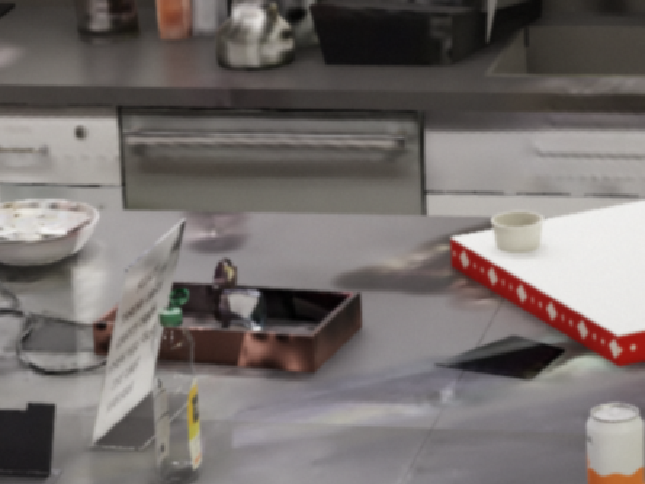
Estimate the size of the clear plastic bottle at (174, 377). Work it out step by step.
True span ≈ 22.6 cm
Edge pixels: (170, 305), (180, 482)
Span in pixels = √((180 − 170)² + (482 − 305)²) = 177 px
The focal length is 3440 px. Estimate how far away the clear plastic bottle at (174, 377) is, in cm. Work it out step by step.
Distance from the camera = focal length × true span ÷ span in pixels = 3440 × 22.6 ÷ 177 = 439.2 cm
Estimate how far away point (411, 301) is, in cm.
495.6
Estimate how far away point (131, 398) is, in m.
4.59
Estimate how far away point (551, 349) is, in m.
4.72
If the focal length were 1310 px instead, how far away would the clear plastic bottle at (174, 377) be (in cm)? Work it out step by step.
Distance from the camera = focal length × true span ÷ span in pixels = 1310 × 22.6 ÷ 177 = 167.3 cm
